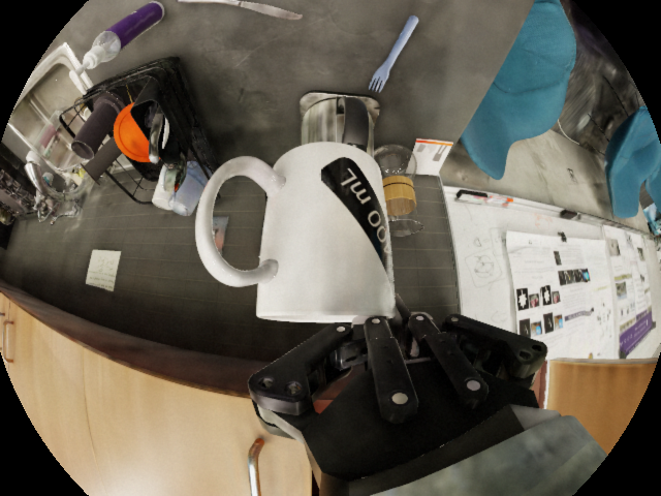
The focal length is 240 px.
Operator: distance from camera to the white mug seen at (x=306, y=266), in metres? Roughly is fine. Leave out the unit.
Robot: 0.11
Operator: Range to the black dish rack seen at (x=133, y=79), in metres? Roughly is fine. Leave out the unit.
Robot: 0.21
Operator: Find the distance between the spot at (x=244, y=341) and the camera. (Unit: metres) Roughly is fine. Leave out the unit.
Robot: 0.49
Operator: Estimate the camera's range to the spot at (x=220, y=56). (Unit: metres) Roughly is fine. Leave out the unit.
Robot: 0.30
